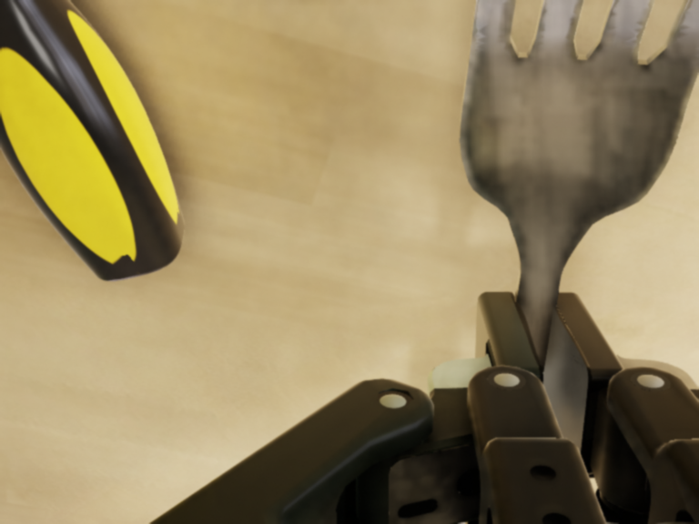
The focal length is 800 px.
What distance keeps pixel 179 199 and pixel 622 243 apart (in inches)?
4.31

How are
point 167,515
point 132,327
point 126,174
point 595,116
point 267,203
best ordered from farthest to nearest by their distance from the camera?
point 132,327, point 267,203, point 126,174, point 595,116, point 167,515

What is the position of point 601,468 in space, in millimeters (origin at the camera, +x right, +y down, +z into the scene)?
(41, 34, 130)

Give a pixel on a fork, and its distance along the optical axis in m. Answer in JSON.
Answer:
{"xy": [610, 140], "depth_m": 0.138}

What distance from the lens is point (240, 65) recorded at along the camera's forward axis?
16.6 centimetres

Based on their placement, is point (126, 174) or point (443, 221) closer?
point (126, 174)

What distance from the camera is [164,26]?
161 millimetres

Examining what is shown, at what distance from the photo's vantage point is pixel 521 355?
13.8cm

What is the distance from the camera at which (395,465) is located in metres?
0.12

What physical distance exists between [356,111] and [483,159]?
40 millimetres

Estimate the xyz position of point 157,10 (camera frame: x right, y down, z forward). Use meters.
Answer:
(-0.038, -0.050, 0.158)

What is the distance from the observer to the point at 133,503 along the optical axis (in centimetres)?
28.5

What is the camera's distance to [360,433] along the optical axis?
11.1cm

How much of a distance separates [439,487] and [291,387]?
0.402ft

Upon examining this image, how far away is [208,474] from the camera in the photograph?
0.27 m

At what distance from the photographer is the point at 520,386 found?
0.402 feet

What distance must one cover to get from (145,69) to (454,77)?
6.5cm

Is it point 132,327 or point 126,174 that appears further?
point 132,327
